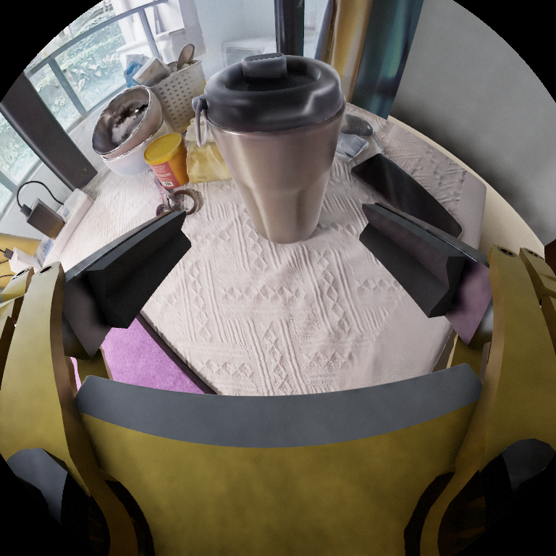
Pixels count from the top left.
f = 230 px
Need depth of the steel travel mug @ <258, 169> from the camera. It's about 4.9 inches away.
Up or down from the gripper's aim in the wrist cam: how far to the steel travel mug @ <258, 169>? You need 1.0 inches up.
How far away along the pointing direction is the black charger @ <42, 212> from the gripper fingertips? The black charger @ <42, 212>: 4.1 inches.
